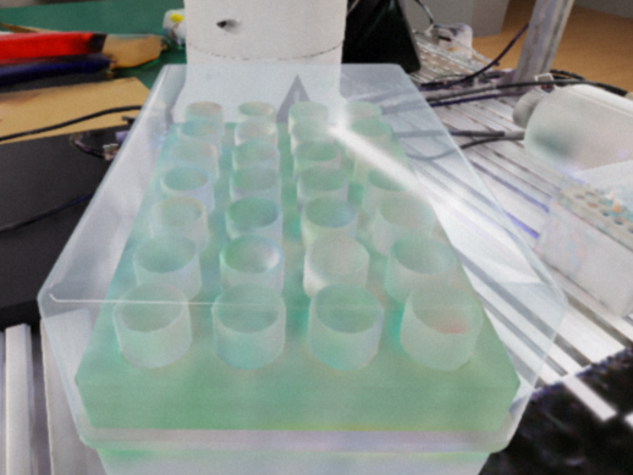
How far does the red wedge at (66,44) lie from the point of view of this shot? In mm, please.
775 millimeters
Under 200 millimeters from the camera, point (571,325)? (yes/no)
no
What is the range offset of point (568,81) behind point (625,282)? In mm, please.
314 millimeters
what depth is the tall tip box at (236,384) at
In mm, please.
82 millimeters
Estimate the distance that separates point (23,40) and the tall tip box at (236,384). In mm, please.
908 millimeters
